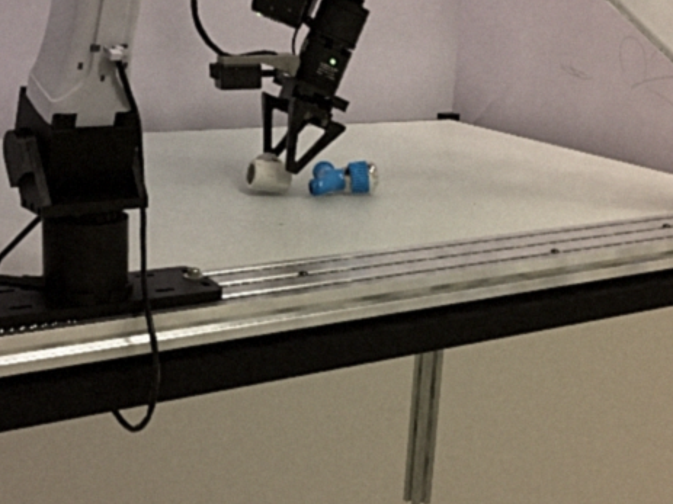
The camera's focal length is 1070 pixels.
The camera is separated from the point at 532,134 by 1.80 m.
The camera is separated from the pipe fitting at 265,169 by 1.23 m.
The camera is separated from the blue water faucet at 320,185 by 1.24 m.
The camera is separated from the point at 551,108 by 1.76 m.
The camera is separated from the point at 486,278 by 0.96 m.
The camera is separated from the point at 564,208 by 1.26 m.
